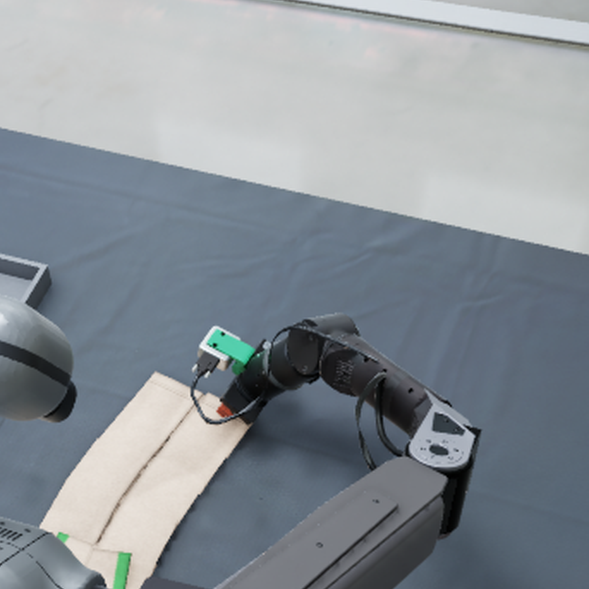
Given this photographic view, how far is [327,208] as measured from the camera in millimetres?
1812

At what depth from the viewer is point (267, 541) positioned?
1.42 m

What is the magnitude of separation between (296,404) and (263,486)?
0.14 meters

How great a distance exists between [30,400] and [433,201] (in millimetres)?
2411

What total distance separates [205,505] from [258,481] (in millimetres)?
76

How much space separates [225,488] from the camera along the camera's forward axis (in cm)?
147.0

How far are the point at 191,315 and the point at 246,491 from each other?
0.31 meters

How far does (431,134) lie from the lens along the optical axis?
3336 mm

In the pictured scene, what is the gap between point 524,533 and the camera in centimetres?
142.8

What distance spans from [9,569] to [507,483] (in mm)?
819

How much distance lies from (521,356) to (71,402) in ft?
2.83

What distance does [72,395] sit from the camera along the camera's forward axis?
2.950 feet

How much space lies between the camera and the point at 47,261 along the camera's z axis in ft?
5.71

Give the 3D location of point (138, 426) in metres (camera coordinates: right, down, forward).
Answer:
(-0.206, 0.174, 1.524)

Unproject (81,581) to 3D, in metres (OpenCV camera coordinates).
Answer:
(-0.160, 0.215, 0.853)

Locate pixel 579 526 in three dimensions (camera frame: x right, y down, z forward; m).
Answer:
(0.347, 0.283, 1.436)

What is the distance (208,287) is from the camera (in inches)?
67.07

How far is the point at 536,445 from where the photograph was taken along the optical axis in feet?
4.97
